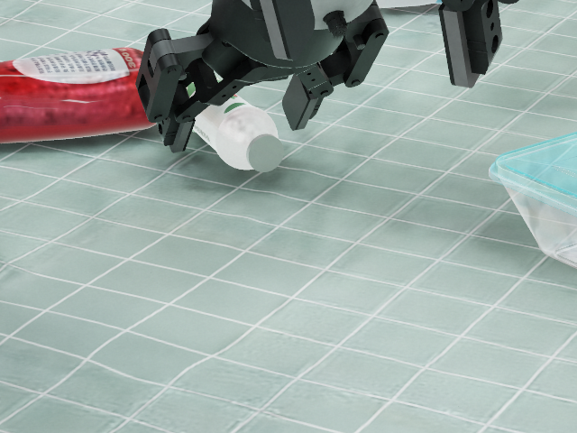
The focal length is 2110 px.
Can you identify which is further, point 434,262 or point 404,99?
point 404,99

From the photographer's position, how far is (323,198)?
1184 millimetres

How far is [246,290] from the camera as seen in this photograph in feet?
3.509

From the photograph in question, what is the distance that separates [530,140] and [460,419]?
36.2cm

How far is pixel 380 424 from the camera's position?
0.938m

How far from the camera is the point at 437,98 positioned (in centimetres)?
133.9

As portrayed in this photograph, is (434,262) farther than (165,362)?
Yes

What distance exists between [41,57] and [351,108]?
0.197 meters

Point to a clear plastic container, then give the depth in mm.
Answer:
(560,238), 1080 mm

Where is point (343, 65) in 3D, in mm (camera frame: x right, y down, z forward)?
(32, -87, 1223)

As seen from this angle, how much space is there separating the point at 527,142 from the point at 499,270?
190 millimetres

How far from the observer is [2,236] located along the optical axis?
113.2cm

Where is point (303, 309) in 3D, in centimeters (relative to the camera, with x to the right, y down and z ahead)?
(0.7, 4.6, 104.8)

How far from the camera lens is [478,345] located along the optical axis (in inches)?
39.84

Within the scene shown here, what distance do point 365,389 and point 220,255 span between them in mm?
168

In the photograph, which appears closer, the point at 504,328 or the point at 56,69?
the point at 504,328

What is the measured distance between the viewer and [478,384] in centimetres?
97.4

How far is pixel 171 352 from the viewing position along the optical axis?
1.004m
